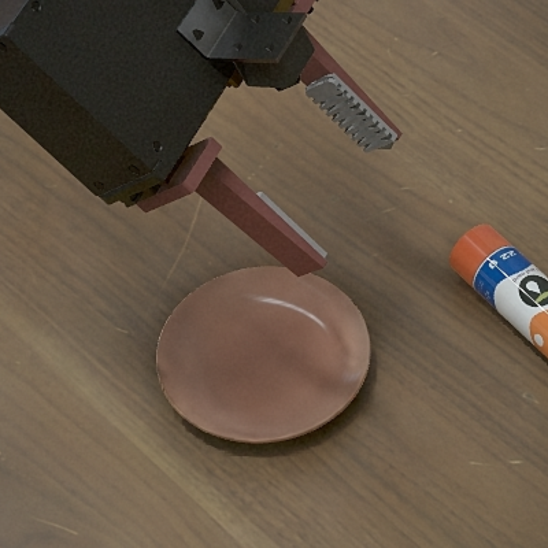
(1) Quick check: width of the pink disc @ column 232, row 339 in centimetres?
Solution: 9.8 centimetres
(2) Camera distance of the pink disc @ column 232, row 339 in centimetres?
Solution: 118.5 centimetres
